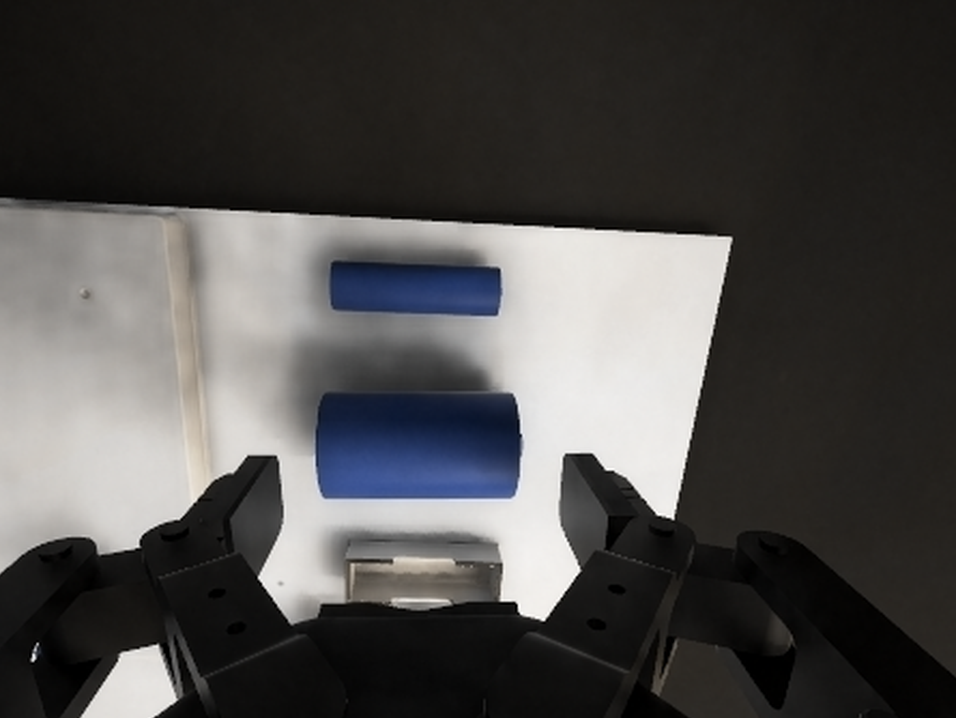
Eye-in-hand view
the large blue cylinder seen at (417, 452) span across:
3.2 centimeters
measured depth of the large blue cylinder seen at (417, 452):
15.6 centimeters
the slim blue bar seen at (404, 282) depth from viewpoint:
15.9 centimeters
